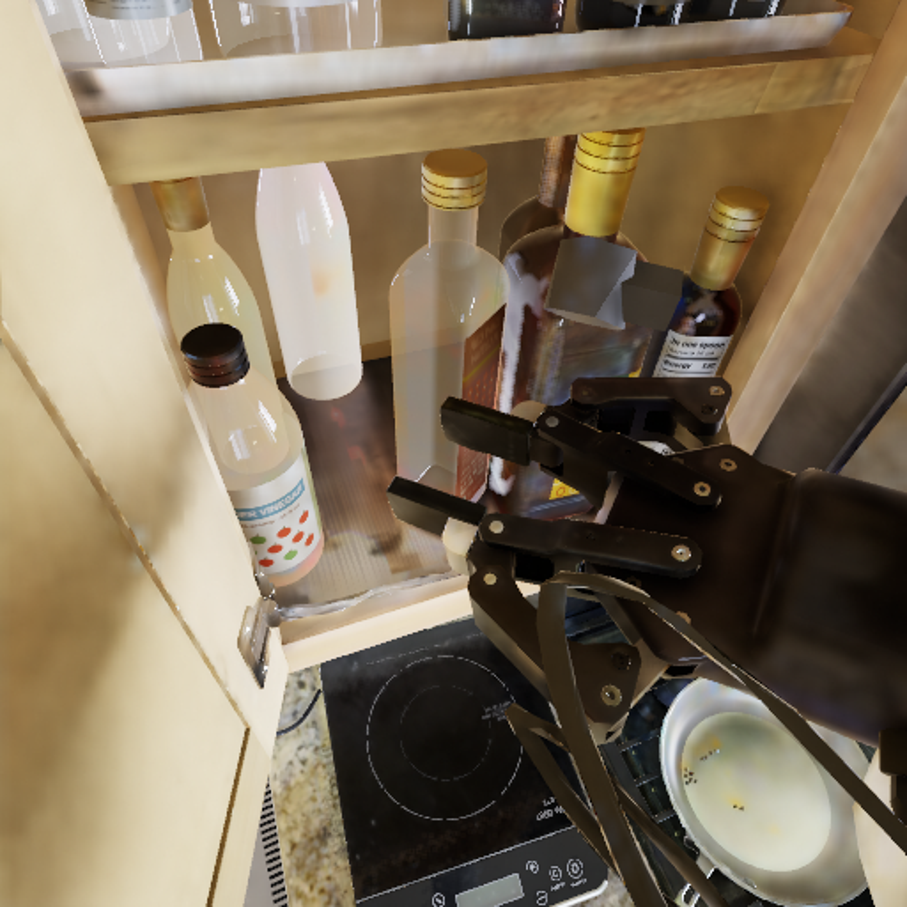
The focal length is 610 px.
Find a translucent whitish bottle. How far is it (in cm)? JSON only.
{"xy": [314, 314], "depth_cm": 47.8}
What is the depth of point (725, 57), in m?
0.247
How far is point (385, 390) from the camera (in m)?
0.559
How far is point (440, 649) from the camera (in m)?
0.871
